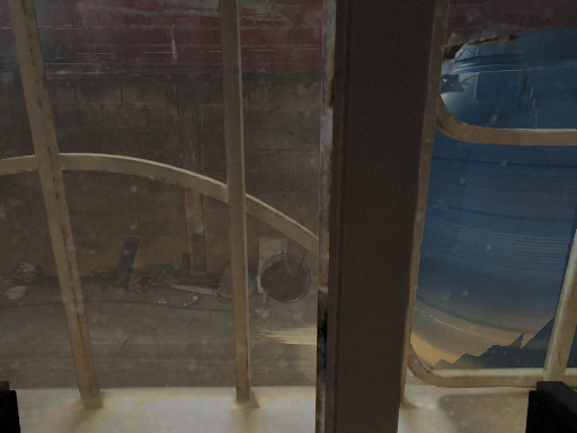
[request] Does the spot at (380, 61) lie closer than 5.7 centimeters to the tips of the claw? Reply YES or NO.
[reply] NO.
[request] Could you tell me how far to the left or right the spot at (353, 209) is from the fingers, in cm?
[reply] Right: 2.8 centimeters.
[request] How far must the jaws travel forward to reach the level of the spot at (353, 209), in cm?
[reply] 6.2 centimeters.
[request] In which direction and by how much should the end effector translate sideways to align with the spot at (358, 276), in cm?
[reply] Right: 3.1 centimeters.
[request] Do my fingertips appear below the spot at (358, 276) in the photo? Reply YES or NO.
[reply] YES.
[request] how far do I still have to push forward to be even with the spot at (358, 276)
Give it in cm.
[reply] 6.5 centimeters.
